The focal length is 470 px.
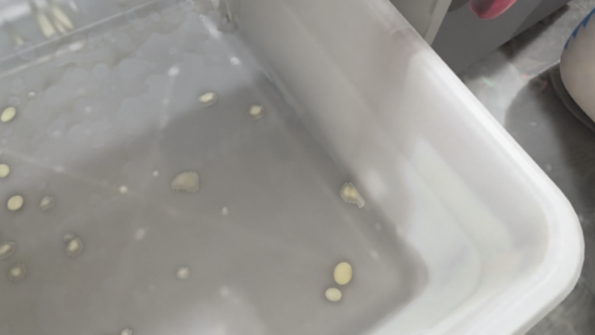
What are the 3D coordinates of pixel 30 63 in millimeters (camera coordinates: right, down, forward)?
(-223, -87, 410)

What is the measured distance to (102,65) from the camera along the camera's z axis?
0.413 meters

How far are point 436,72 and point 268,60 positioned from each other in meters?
0.197

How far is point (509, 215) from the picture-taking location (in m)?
0.236

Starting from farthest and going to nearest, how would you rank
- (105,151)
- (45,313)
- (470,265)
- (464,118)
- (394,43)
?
(105,151) > (45,313) > (470,265) > (394,43) > (464,118)

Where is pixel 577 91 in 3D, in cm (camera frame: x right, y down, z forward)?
(24.4, -6.6, 39.3)

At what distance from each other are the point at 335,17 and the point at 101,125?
21.3 centimetres

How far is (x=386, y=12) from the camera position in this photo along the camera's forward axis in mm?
257

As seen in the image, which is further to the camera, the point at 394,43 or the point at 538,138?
the point at 538,138

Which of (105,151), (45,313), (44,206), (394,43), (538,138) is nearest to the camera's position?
(394,43)

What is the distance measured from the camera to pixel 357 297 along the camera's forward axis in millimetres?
339

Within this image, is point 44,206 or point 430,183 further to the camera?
point 44,206

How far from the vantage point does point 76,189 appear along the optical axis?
0.364 meters

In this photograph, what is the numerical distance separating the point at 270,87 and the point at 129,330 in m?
0.219

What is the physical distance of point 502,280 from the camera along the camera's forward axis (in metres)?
0.233

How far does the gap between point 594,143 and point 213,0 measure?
1.238 ft

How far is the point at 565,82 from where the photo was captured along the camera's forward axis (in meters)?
0.407

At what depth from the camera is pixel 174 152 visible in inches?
15.02

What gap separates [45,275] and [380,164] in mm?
245

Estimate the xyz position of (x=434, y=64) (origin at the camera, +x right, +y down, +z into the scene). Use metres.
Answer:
(0.073, -0.054, 0.244)

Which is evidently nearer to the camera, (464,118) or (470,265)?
(464,118)

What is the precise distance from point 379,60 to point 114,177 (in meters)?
0.223

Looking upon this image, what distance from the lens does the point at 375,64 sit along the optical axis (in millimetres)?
279
